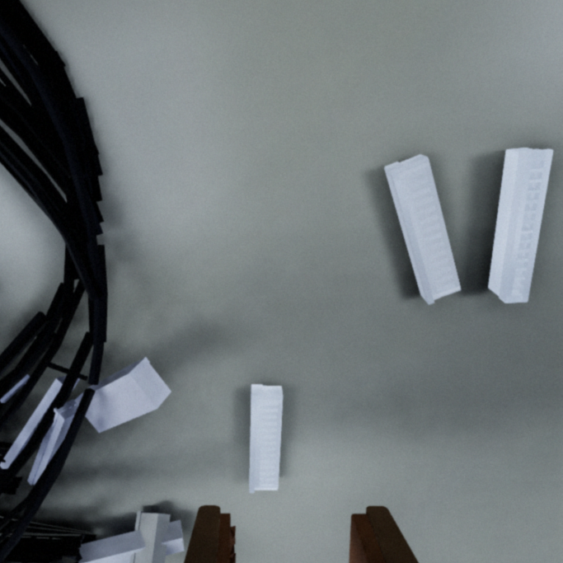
From where the picture was taken, the white connector near (260, 405) is about 108 millimeters away.
Centering the claw on the white connector near (260, 405) means moving it 6 millimeters to the left and 18 millimeters up.
The planar move that aligns the end effector with the loose white connector near (419, 180) is 24 millimeters to the right and 70 millimeters up.
Aligning the fingers with the point at (411, 374), as seen in the wrist camera, takes a vertical move of 24 millimeters up.
